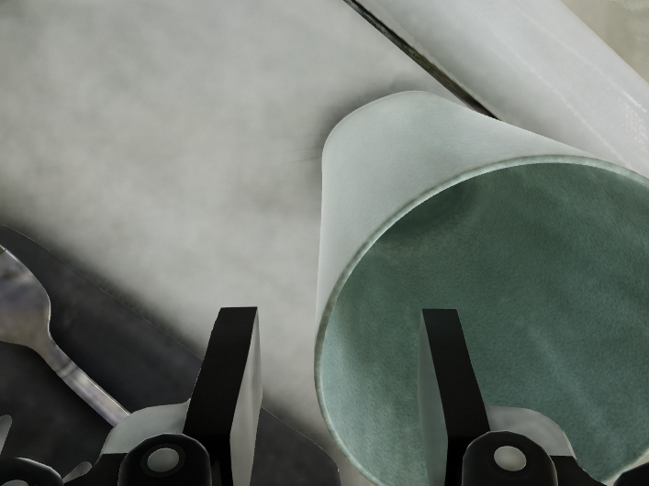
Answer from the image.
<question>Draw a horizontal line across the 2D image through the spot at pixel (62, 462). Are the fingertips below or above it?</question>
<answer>Above</answer>
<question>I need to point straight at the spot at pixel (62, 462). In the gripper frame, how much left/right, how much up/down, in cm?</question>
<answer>Left 10.6 cm / down 11.7 cm</answer>
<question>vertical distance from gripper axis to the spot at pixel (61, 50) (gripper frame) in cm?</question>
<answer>Up 3.3 cm</answer>
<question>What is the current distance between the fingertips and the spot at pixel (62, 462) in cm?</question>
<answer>18.4 cm</answer>
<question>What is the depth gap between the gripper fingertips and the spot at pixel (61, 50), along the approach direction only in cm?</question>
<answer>12.2 cm</answer>
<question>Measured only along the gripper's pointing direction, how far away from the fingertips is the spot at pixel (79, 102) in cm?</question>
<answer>12.2 cm</answer>
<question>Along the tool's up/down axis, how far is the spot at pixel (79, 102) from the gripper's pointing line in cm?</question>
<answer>Up 1.6 cm</answer>
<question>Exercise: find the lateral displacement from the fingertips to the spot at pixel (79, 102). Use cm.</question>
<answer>Left 8.8 cm</answer>
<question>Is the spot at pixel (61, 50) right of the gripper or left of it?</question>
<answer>Left</answer>
